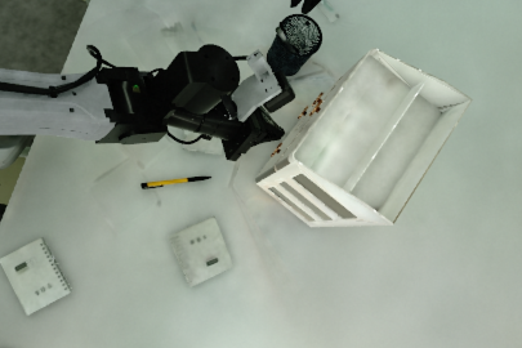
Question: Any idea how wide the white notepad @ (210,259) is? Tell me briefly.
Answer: Around 3.6 inches, I'd say.

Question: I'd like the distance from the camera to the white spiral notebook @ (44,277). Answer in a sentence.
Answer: I'd say 22.5 inches.

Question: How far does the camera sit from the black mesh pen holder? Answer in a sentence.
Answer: I'd say 25.5 inches.

